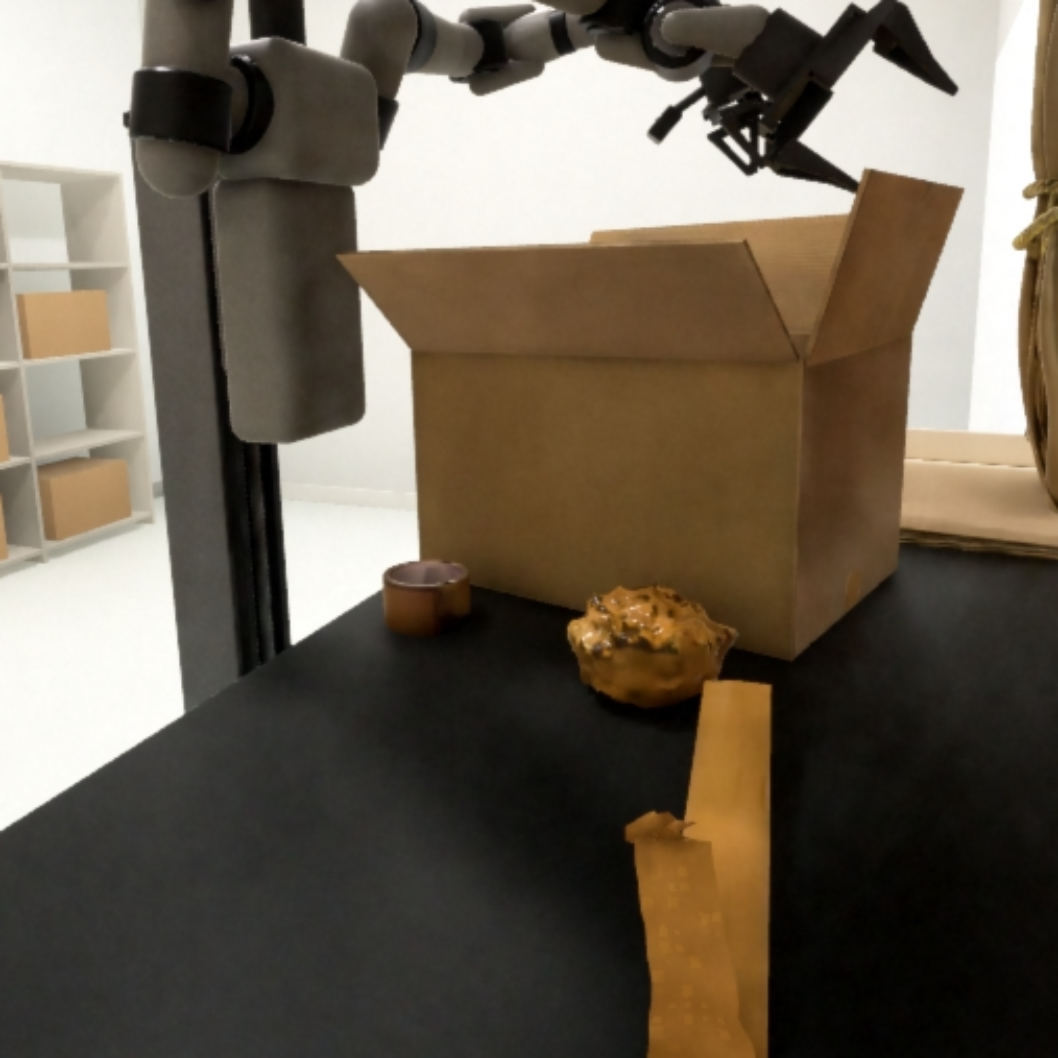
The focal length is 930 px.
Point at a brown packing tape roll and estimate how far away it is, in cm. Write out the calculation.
Location: (407, 589)
Endpoints: (384, 599), (469, 595)
Size in pixels = sqrt((469 - 384)^2 + (599 - 595)^2) = 85 px
Real size ≈ 8.0 cm
Distance = focal length * real size / size in pixels = 930 * 8.0 / 85 = 87.5 cm
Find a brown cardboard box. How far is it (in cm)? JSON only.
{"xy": [650, 451], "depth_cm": 82.2}
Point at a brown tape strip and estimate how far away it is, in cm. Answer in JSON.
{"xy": [683, 919], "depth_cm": 38.7}
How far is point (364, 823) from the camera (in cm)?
56.8
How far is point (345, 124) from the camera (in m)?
0.994
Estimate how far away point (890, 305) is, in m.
0.835
